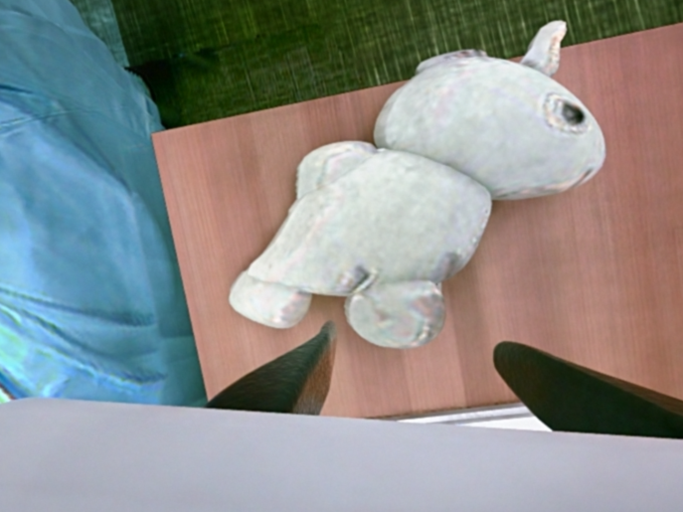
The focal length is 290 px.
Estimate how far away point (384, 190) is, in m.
0.168
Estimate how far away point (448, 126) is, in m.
0.159
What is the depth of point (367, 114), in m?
0.223
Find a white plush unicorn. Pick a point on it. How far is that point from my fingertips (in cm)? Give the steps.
Where the fingertips would meet: at (413, 340), depth ≈ 15.3 cm
White plush unicorn: at (503, 131), depth ≈ 15.1 cm
Forward = object depth - fingertip depth = 15.1 - 15.3 = -0.2 cm
Right of the fingertips ≈ 4.7 cm
Down from the fingertips ≈ -11.1 cm
Straight-line distance = √(forward² + right² + down²) = √((-0.2)² + 4.7² + (-11.1)²) = 12.1 cm
